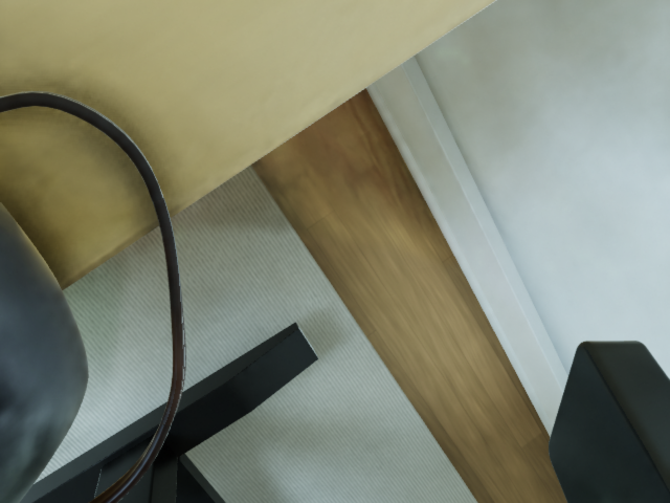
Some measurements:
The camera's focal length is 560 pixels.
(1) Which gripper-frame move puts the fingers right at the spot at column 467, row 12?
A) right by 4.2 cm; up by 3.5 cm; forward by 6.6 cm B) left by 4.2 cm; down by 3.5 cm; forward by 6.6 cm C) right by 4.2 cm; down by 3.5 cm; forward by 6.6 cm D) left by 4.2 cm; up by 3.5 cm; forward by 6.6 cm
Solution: A
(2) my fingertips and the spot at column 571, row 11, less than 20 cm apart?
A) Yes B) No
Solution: B
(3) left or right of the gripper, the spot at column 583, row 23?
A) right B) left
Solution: A
